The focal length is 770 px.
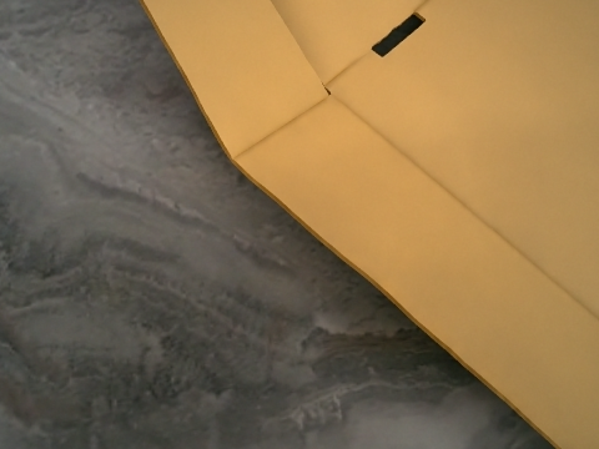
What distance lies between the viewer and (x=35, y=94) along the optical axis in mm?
197

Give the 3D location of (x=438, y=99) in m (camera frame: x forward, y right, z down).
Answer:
(0.193, 0.035, -0.031)

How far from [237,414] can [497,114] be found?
0.098 metres

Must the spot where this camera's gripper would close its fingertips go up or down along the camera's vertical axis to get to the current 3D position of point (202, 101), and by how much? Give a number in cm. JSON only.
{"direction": "up", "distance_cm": 3.4}

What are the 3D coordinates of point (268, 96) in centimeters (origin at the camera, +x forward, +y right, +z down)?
(17.4, -0.7, -2.9)

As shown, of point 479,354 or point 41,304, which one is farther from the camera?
point 41,304

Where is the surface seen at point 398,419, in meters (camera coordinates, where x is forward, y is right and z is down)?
(0.178, 0.023, 0.045)

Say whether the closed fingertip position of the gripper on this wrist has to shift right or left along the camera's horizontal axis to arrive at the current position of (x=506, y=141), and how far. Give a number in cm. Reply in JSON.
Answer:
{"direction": "right", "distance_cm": 5.5}

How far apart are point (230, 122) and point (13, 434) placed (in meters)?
0.084

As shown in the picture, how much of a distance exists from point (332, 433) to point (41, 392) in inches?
2.63

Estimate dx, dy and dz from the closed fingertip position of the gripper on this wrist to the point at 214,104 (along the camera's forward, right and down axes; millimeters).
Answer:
(63, -14, -34)

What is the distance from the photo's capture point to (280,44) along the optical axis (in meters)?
0.181

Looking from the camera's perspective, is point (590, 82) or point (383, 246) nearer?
point (383, 246)

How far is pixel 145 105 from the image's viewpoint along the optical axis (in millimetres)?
199

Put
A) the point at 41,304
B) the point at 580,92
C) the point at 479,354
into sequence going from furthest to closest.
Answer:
1. the point at 580,92
2. the point at 41,304
3. the point at 479,354

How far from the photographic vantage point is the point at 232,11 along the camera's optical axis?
0.174 m

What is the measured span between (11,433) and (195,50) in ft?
0.307

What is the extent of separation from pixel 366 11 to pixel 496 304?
84mm

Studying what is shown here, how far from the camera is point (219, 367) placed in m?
0.178

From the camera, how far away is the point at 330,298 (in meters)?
0.186

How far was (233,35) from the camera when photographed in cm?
17.2

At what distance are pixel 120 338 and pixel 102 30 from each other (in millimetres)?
85

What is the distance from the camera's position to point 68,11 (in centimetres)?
20.6

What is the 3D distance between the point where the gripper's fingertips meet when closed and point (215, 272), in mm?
86

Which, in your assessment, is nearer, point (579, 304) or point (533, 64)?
point (579, 304)

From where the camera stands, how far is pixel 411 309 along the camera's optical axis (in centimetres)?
15.5

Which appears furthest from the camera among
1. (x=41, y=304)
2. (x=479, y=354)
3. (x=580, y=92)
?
(x=580, y=92)
